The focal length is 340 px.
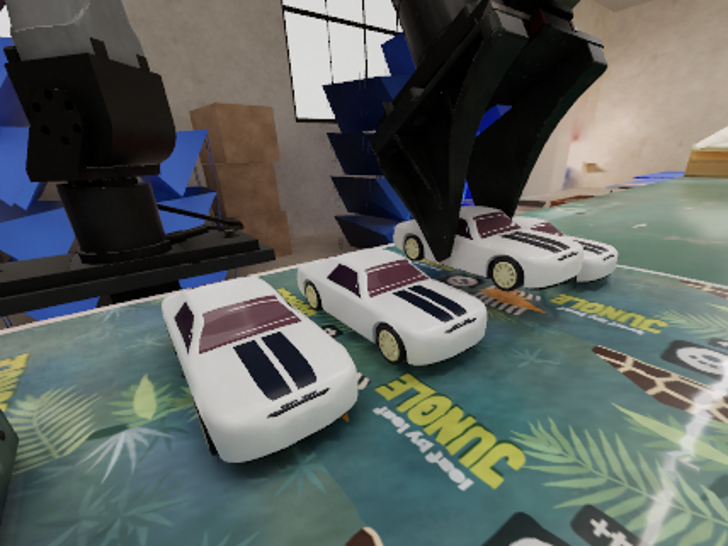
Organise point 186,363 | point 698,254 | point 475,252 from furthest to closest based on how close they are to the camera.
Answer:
point 698,254 → point 475,252 → point 186,363

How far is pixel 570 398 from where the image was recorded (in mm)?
124

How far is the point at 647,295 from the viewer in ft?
0.686

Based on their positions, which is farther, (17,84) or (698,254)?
(698,254)

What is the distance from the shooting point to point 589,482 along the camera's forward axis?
0.090 m

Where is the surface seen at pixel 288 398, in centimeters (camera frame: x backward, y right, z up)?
(-10.6, -2.3, -4.1)

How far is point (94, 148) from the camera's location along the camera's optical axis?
262mm

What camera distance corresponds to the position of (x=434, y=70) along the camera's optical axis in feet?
0.605

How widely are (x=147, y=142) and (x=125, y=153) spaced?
2.1 centimetres

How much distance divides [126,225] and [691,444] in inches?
14.45

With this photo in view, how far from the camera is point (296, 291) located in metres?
0.255

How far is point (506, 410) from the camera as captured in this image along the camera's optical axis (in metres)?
0.121

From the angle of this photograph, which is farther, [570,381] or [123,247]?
[123,247]

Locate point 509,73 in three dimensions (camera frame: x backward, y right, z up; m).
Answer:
(-0.185, 0.080, 0.105)

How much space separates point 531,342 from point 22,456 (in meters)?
0.210

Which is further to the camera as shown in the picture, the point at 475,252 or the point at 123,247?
the point at 123,247

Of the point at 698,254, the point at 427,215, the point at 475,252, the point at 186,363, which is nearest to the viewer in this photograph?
the point at 186,363

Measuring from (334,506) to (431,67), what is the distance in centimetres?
20.3

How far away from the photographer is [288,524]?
0.088m

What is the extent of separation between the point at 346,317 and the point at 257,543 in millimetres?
111

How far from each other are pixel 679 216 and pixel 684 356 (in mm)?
444

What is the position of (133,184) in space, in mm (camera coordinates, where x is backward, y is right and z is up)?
(-304, -188, 70)

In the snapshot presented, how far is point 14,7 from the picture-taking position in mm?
248
